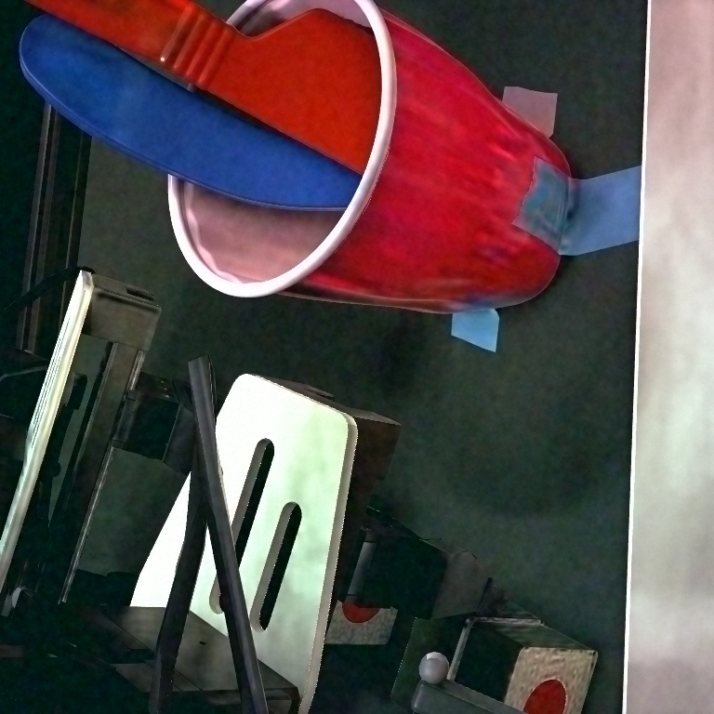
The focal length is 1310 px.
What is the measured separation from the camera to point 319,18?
399 millimetres

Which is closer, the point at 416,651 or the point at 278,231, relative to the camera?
the point at 416,651

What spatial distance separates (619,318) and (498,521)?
7.9cm

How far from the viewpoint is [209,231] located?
416 mm

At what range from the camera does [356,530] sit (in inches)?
12.67

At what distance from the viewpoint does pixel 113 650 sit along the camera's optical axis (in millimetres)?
282

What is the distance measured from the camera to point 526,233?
0.41 metres

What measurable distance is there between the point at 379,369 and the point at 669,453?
136mm

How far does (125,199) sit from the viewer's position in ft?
2.11

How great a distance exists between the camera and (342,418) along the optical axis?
0.991 ft

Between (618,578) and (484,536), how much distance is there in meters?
0.06

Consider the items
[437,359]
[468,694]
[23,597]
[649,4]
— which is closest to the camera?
[468,694]

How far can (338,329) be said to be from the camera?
1.679 feet

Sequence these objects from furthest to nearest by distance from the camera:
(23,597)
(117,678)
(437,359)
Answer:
(437,359)
(23,597)
(117,678)

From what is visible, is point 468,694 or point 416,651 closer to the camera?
point 468,694

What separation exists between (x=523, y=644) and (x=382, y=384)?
13.8 centimetres

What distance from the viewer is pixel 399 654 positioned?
1.505ft

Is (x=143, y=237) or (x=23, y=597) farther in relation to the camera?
(x=143, y=237)

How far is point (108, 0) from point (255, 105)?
0.05m

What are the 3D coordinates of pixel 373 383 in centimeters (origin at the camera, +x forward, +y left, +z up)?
(49.2, -0.6, -1.0)

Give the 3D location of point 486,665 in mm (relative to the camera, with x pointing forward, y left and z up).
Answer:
(382, -38, -90)

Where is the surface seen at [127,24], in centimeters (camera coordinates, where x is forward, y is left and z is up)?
(39.0, 6.8, 9.9)

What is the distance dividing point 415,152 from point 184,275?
25.1 centimetres
